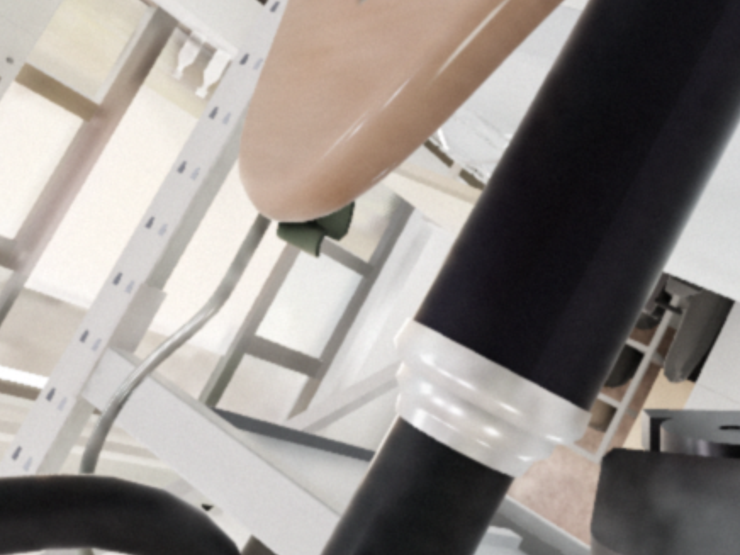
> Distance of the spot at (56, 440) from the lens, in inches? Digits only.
33.6
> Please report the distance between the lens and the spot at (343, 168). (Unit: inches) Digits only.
5.8
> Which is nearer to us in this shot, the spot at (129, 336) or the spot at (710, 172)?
spot at (710, 172)
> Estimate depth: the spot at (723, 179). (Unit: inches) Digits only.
28.4
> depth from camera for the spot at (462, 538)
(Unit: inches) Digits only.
7.9
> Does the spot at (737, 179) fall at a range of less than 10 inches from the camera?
No.
